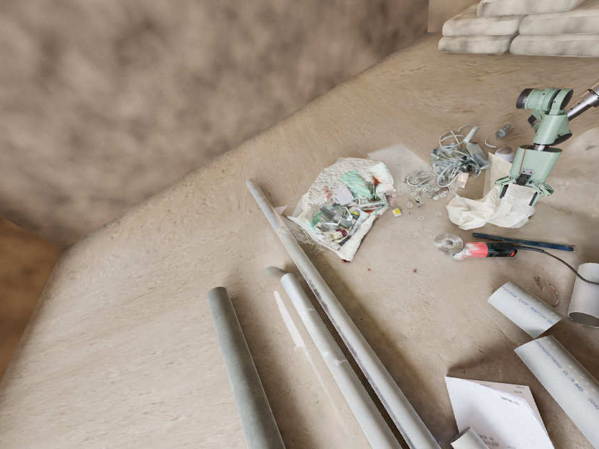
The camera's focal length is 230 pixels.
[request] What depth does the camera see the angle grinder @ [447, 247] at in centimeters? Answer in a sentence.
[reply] The camera is 99.9 cm from the angle grinder @ [447, 247].
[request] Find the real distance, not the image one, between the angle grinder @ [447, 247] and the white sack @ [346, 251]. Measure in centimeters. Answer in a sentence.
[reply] My estimate is 45.5 cm.
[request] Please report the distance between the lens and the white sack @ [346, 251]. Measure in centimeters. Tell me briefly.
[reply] 124.2 cm or so.
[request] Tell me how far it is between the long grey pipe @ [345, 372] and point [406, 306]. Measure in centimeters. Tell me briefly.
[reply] roughly 37.4 cm
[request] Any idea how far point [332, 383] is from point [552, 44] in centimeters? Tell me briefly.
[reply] Looks like 268.1 cm.
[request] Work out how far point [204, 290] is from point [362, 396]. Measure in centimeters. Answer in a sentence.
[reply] I'd say 103.8 cm.
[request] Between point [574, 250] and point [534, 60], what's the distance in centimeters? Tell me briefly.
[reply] Around 176.9 cm.
